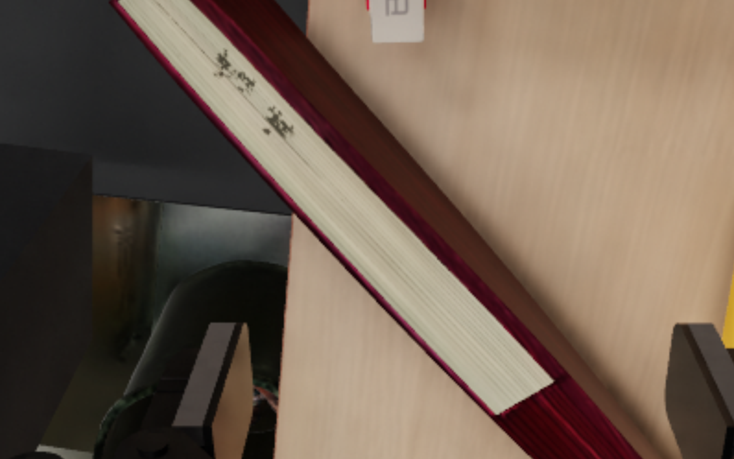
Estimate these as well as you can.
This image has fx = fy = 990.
**The dark red folding fan at (281, 89) is how far from the camera?**
29.4cm.

**What's the extra depth of the spot at (43, 275) beyond the spot at (331, 203)?**
26.1cm.

**How far is the dark red folding fan at (281, 89) to the spot at (43, 275)?**
32.7cm.

